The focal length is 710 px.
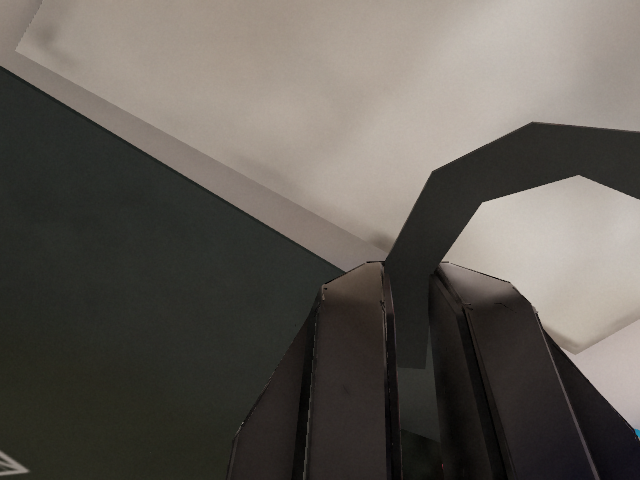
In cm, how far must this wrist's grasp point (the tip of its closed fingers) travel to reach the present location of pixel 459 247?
3.1

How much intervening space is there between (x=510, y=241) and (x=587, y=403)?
6.6 centimetres

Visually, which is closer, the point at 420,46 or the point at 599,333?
the point at 420,46

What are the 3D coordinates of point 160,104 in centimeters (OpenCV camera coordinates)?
(-2.4, -2.1, 10.9)

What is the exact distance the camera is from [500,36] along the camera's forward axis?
0.339 feet

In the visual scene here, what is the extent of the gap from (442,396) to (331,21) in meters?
0.053

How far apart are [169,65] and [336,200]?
0.123ft

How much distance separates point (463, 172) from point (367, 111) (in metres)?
0.023

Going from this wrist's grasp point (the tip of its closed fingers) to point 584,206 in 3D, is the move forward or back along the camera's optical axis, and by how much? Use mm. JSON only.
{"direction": "forward", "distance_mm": 22}

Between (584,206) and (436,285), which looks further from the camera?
(584,206)

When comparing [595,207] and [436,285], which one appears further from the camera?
[595,207]

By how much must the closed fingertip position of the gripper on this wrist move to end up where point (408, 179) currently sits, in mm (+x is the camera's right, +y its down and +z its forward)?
(2, -16, 15)

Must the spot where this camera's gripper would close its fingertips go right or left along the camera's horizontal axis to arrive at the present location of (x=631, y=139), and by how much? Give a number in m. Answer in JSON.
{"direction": "right", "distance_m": 0.027}

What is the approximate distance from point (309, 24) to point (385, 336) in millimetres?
50

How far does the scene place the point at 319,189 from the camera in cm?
12.3

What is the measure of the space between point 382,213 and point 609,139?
4.5 centimetres

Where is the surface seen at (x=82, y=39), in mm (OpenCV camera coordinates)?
(-33, -28, 101)

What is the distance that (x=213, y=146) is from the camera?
0.115 m

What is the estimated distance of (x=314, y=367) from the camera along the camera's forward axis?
2.69 inches

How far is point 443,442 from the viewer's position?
90mm

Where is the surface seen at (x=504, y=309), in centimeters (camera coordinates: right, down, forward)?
(1.9, 0.7, 7.5)

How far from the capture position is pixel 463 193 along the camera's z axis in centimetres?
9.7

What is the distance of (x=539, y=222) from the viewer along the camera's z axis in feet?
0.432

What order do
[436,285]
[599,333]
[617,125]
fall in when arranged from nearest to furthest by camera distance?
1. [436,285]
2. [617,125]
3. [599,333]

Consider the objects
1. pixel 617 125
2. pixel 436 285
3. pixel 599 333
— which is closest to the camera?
pixel 436 285

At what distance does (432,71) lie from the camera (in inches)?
4.22

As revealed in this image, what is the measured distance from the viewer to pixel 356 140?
0.116 metres
